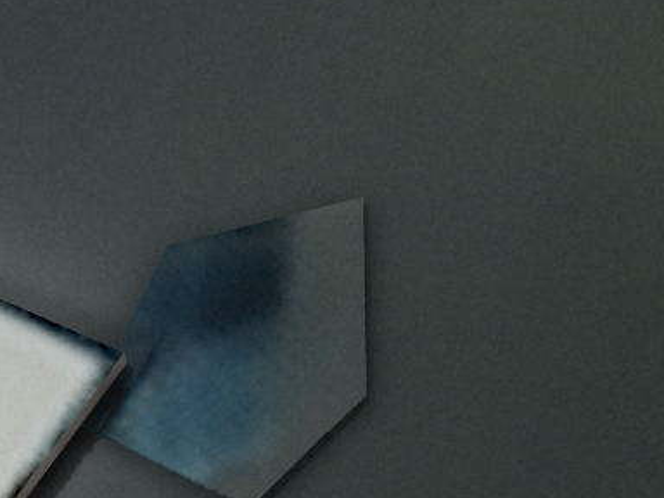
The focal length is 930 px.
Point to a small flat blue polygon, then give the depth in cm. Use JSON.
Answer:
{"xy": [244, 412], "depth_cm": 26.4}

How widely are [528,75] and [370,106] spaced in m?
0.06

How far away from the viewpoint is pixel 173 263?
28.8cm

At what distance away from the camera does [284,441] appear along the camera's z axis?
10.23 inches

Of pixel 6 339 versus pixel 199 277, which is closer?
pixel 6 339

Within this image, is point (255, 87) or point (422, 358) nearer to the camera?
point (422, 358)

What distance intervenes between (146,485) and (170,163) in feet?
0.37

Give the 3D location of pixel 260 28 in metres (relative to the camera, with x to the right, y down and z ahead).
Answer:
(-0.027, -0.079, 0.346)

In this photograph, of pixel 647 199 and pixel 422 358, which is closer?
pixel 422 358

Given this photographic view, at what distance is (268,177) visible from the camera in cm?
31.1

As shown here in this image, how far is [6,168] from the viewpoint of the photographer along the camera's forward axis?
30.6 centimetres

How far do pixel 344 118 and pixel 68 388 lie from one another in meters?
0.14

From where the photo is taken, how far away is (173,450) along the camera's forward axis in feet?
0.84

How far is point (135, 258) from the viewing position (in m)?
0.29

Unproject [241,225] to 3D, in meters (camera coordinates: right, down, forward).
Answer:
(-0.030, -0.007, 0.301)

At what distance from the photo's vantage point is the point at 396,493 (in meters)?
0.26

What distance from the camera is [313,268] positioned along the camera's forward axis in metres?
0.29

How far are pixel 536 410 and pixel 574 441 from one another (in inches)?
0.53
